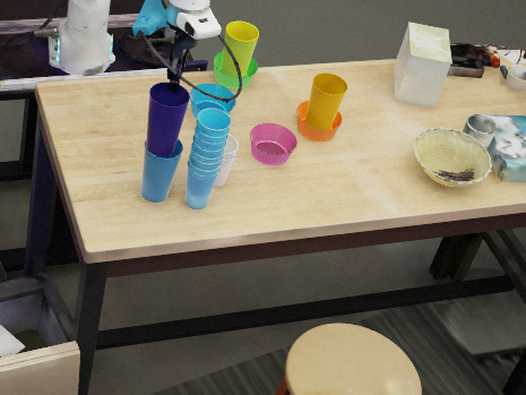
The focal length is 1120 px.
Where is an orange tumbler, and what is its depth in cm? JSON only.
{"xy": [324, 96], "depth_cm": 277.3}
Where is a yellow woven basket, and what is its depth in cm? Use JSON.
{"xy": [446, 156], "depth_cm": 287.8}
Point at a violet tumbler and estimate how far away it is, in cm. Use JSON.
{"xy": [172, 106], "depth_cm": 239.8}
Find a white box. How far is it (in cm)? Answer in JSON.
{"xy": [419, 61], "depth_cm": 295.3}
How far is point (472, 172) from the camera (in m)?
2.821
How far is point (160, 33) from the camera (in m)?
3.254
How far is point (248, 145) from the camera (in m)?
2.809
